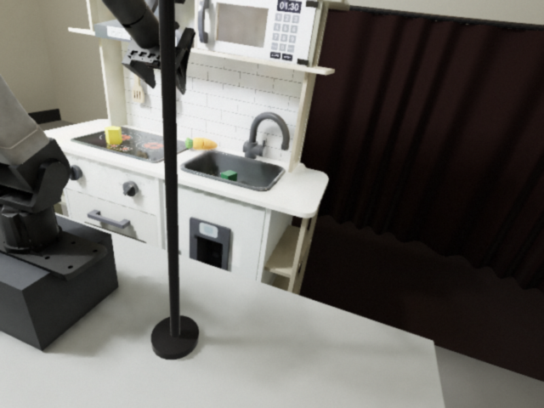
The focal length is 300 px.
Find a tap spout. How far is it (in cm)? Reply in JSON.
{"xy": [286, 131], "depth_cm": 78.3}
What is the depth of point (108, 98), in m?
0.914
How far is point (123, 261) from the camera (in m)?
0.603
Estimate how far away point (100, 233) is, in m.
0.488
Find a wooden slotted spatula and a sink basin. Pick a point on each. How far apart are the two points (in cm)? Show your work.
Wooden slotted spatula: pixel (135, 89), depth ≈ 92.7 cm
Sink basin: pixel (252, 172), depth ≈ 86.3 cm
Offset in the image plane ≈ 44.2 cm
Depth offset = 92.7 − 86.3 = 6.4 cm
Total distance = √(offset in the image plane² + depth offset²) = √(44.2² + 6.4²) = 44.7 cm
